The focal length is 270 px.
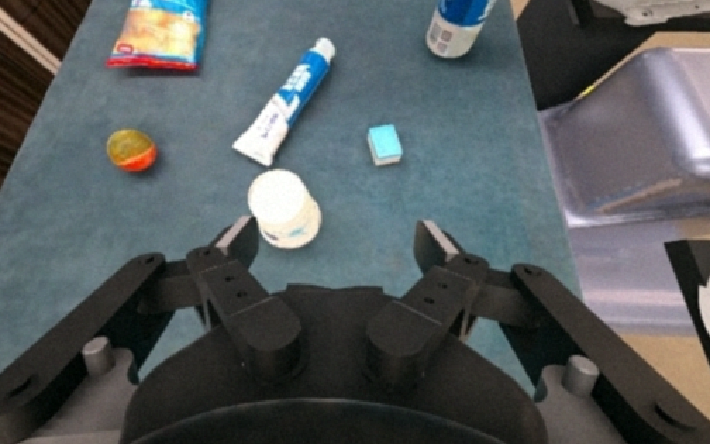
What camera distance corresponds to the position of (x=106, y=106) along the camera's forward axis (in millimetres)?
336

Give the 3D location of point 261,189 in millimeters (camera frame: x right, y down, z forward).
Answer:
(-92, -32, 248)

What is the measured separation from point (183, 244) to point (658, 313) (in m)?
0.945

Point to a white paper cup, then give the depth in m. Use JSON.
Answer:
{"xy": [286, 207], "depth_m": 0.245}

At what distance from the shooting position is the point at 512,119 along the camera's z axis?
1.258 feet

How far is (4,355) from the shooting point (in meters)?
0.257

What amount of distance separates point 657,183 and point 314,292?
1.715ft

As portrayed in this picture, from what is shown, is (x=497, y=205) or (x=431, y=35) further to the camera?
(x=431, y=35)

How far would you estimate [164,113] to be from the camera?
0.341 metres

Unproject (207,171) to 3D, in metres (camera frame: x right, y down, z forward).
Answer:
(-0.194, -0.067, 0.326)

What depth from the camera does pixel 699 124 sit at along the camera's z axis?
1.209ft

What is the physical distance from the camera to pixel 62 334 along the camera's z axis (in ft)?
0.199

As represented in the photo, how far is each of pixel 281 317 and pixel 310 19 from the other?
49.4cm

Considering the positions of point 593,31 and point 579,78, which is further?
point 579,78

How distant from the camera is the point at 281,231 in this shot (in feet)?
0.846

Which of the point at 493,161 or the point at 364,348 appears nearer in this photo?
the point at 364,348

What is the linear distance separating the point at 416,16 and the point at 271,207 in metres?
0.404

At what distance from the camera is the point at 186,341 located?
27.8 cm

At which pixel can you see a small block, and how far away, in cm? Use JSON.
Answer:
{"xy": [389, 144], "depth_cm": 33.2}
